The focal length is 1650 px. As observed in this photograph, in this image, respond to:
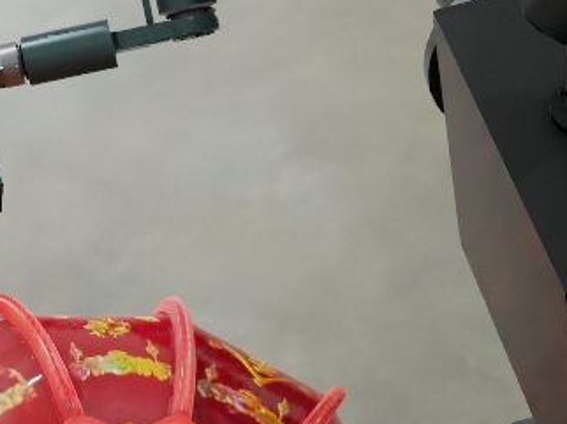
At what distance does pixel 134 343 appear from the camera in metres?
1.313

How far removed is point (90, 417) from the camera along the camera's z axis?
4.049 feet

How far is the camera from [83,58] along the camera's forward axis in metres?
1.724

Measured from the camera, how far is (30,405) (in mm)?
1243

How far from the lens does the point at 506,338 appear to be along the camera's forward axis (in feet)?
4.454

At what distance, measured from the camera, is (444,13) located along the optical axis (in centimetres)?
128.3

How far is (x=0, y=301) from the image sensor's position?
1342mm

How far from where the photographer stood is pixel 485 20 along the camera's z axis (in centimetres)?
126.9
